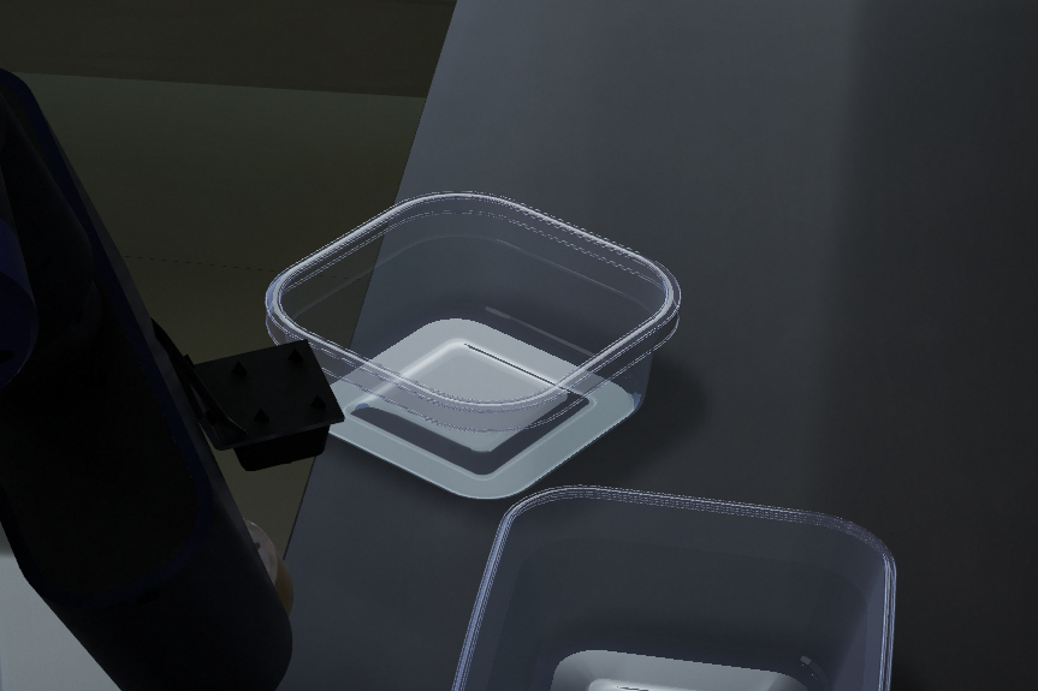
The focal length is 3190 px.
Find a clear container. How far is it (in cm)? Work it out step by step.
Location: (464, 375)
Endpoints: (298, 261), (634, 413)
Size in the image = √((634 − 298)² + (413 − 261)²) = 369 px
Actual size ≈ 12.9 cm
Distance = focal length × actual size / size in the image = 3190 × 12.9 / 369 = 111.5 cm
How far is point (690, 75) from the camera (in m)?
1.342
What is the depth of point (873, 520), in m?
1.079
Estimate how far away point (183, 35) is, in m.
2.835
